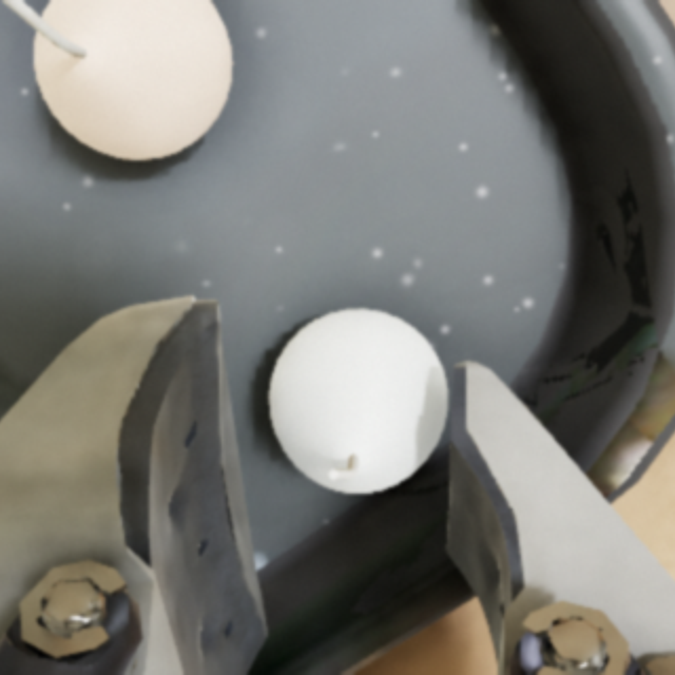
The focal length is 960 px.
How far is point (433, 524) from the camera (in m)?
0.136
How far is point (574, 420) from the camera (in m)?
0.128
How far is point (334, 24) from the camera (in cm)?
13.3
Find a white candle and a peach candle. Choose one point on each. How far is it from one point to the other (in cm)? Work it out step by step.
White candle: at (368, 439), depth ≈ 11.2 cm
Peach candle: at (176, 87), depth ≈ 11.2 cm
Offset across the image ≈ 4.7 cm
Depth offset = 11.2 − 11.2 = 0.0 cm
Total distance = √(offset across the image² + depth offset²) = √(4.7² + 0.0²) = 4.7 cm
